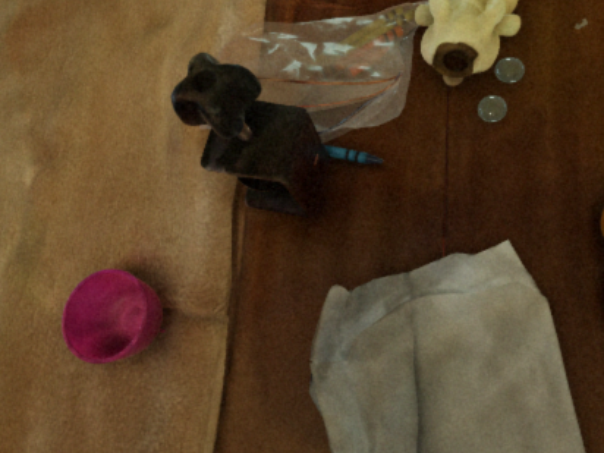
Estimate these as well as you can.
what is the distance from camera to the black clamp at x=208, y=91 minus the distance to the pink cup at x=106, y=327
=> -0.103 meters
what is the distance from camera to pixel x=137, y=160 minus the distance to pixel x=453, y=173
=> 0.067 meters
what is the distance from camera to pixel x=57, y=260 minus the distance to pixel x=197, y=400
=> 0.062 meters
